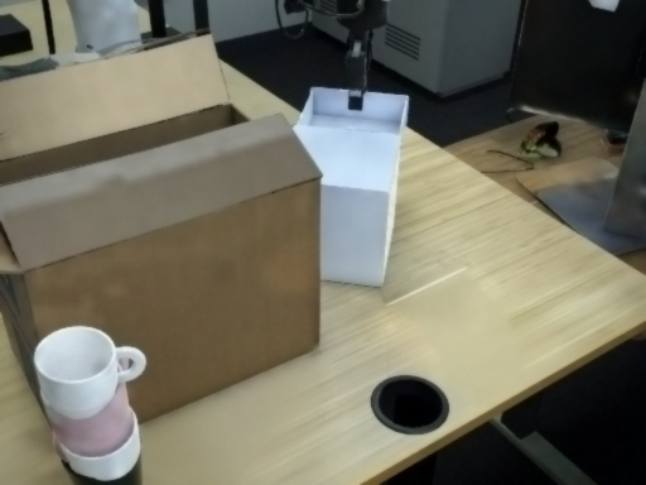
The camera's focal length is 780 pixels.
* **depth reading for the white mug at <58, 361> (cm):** 65.8
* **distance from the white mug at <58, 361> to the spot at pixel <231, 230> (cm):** 23.2
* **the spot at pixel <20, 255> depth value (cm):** 70.4
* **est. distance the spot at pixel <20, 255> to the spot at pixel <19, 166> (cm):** 20.4
